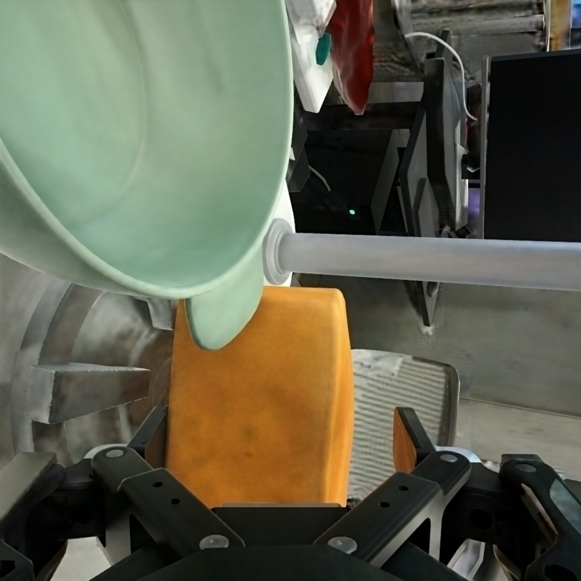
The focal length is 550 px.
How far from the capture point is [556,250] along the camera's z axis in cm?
28.5

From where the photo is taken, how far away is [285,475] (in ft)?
0.567

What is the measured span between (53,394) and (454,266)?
21.7 cm

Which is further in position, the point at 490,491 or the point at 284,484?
the point at 284,484

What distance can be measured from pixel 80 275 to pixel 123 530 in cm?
6.6

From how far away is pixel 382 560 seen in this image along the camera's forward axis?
0.356 feet

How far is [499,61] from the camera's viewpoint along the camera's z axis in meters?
1.557

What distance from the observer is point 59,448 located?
192 mm

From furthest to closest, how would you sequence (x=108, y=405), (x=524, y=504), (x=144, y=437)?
(x=108, y=405) > (x=144, y=437) > (x=524, y=504)

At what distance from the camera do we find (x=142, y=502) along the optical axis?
0.399 feet

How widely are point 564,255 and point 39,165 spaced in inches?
9.86

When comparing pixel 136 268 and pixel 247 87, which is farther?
pixel 247 87

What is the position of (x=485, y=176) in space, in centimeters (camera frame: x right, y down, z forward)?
(65.9, -38.4, 185.0)

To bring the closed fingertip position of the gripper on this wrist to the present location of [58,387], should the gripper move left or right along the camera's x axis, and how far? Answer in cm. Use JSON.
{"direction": "left", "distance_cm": 7.0}

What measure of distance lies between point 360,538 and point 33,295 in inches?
5.45

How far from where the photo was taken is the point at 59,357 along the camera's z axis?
0.189m

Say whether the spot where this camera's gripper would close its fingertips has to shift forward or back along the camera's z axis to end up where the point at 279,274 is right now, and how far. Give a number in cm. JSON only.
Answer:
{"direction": "forward", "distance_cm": 14.8}

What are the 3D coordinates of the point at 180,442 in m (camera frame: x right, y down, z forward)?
(-0.036, 0.050, 0.180)

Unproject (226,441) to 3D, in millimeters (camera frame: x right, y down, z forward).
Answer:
(-21, 49, 179)

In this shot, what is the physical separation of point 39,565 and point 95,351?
0.275ft

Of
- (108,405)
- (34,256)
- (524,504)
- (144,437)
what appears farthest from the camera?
(108,405)

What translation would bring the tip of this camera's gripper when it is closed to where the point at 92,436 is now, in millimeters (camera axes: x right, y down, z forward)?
(-74, 5, 0)

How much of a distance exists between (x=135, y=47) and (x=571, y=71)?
1.656m

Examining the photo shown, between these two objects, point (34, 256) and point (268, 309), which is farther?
point (268, 309)

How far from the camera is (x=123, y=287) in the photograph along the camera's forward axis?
10.8cm

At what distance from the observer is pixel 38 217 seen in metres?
0.089

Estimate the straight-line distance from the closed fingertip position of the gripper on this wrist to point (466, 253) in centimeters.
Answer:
15.3
